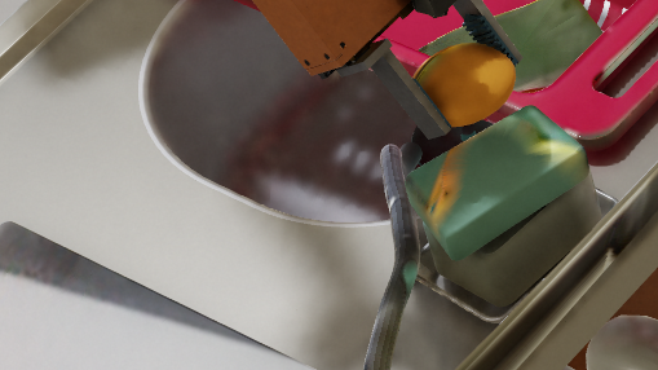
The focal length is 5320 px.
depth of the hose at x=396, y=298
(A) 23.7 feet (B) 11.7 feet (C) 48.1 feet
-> (B)
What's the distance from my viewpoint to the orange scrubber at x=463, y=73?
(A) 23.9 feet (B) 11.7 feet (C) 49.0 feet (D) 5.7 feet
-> (B)
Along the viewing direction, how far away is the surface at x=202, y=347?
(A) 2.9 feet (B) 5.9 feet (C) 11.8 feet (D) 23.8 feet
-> (C)
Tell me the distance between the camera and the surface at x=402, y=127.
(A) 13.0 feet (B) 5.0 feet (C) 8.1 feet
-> (A)
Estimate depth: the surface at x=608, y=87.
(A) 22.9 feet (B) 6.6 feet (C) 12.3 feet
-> (C)
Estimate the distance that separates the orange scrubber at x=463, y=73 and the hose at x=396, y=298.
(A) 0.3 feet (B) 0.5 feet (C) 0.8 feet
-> (B)
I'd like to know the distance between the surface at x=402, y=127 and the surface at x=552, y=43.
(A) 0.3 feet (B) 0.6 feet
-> (B)
